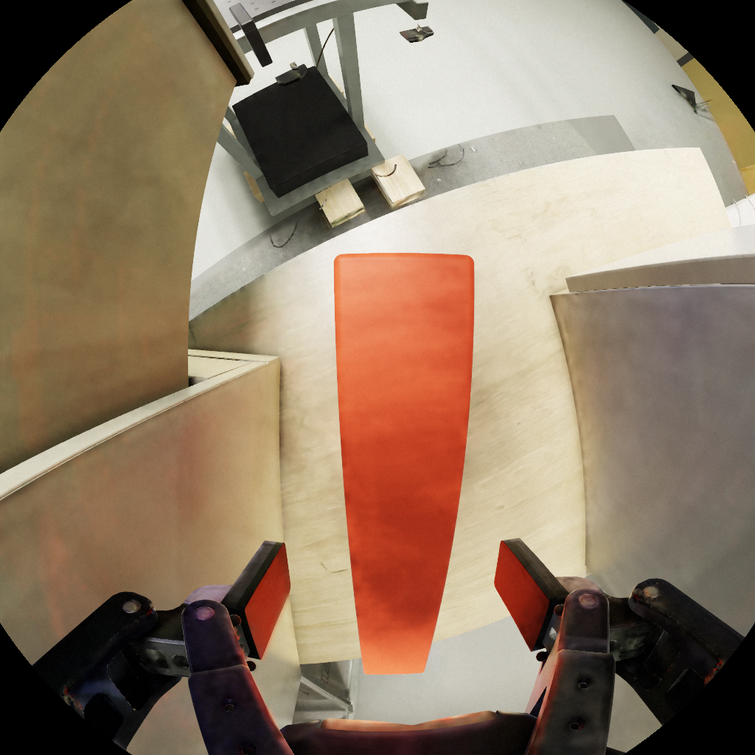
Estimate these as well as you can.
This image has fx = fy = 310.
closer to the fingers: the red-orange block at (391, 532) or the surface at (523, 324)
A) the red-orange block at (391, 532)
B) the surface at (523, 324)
A
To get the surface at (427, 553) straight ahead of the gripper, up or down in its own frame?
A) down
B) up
A
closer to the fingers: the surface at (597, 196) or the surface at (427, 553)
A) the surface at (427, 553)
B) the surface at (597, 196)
A
